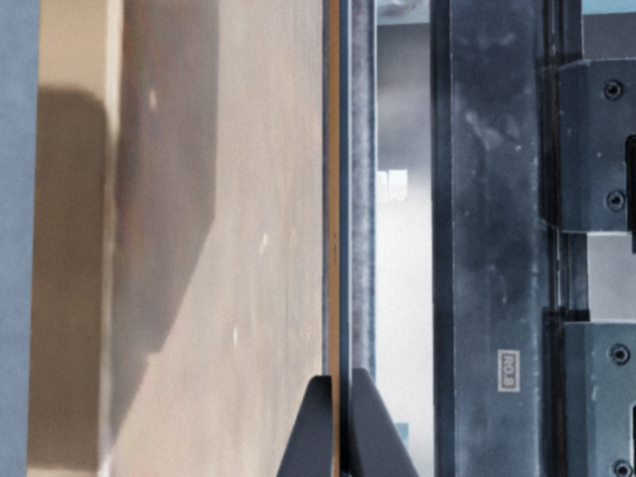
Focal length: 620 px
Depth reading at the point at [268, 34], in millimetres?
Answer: About 324 mm
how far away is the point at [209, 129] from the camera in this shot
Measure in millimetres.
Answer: About 221 mm
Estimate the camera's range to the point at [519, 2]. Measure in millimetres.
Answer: About 556 mm
